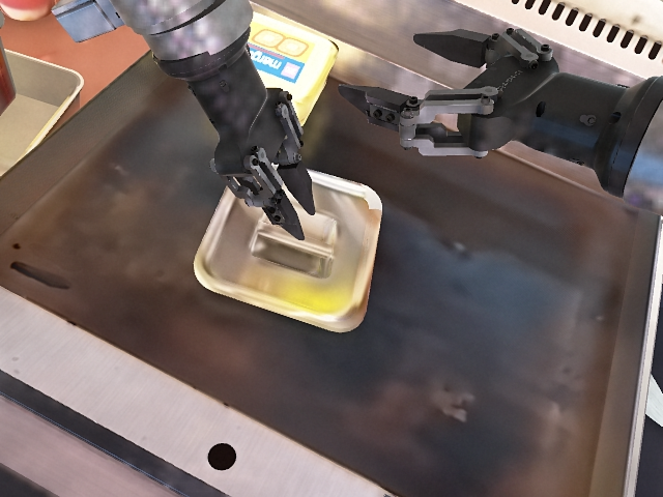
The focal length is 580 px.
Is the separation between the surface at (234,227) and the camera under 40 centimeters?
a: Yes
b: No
b
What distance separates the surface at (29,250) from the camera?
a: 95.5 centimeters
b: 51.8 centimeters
b
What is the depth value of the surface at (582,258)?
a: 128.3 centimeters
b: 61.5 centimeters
b
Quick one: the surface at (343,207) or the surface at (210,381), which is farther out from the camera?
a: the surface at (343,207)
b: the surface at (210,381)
a
